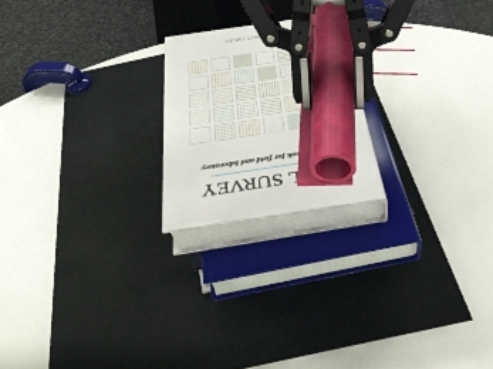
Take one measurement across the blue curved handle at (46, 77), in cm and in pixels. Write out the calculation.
Actual size ≈ 8.2 cm
Edge pixels: (22, 77), (90, 77)
Size in the image = 90 - 22 = 68 px
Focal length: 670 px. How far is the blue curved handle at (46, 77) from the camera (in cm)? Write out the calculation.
Distance = focal length × actual size / size in the image = 670 × 8.2 / 68 = 80.8 cm
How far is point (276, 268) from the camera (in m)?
0.544
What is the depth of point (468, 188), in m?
0.677
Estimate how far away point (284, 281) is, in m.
0.569
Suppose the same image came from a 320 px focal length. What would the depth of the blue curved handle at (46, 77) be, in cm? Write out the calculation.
Distance = focal length × actual size / size in the image = 320 × 8.2 / 68 = 38.6 cm
